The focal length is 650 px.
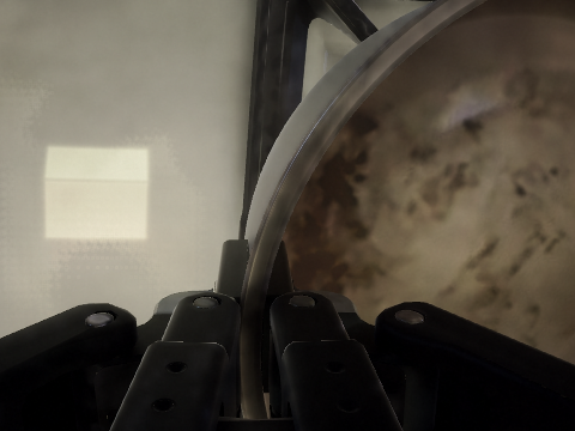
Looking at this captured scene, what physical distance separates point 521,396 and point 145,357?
54 mm

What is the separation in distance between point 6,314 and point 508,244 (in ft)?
0.635

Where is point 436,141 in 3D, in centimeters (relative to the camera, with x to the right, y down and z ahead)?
(4.1, -2.0, 18.1)

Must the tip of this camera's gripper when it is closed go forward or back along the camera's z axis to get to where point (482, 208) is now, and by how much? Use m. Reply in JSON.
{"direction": "forward", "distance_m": 0.026}

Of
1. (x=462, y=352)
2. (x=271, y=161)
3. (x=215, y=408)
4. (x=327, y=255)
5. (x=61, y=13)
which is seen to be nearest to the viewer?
(x=215, y=408)

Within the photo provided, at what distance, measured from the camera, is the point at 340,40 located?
0.921ft

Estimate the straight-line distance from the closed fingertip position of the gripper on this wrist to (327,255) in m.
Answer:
0.028

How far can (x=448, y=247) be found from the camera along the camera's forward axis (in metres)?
0.192

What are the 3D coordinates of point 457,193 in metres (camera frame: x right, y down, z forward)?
(0.048, -0.006, 0.187)

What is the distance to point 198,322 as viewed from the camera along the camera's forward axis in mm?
110

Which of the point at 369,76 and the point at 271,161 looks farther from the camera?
the point at 271,161

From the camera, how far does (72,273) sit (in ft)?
0.860

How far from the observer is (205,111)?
25.4 cm

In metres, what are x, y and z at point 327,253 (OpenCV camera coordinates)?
(0.011, 0.011, 0.184)

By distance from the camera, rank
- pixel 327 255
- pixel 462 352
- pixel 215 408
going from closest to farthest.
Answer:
1. pixel 215 408
2. pixel 462 352
3. pixel 327 255

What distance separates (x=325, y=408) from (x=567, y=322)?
0.508 ft

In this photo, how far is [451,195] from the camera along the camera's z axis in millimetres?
187

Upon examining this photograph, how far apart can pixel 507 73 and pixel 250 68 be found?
10.5cm

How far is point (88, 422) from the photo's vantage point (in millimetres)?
111

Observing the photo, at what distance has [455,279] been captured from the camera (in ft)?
0.644

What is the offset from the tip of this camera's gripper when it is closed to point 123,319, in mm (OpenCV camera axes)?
(-20, 3, -54)

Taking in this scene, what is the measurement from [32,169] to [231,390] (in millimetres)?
173

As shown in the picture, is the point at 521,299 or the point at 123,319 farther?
the point at 521,299

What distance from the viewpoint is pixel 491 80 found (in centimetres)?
17.9

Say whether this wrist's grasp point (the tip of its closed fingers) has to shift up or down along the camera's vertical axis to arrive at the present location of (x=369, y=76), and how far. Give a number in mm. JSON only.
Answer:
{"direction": "up", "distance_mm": 39}

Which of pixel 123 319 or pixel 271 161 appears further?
pixel 271 161

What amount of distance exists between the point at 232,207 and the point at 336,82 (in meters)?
0.133
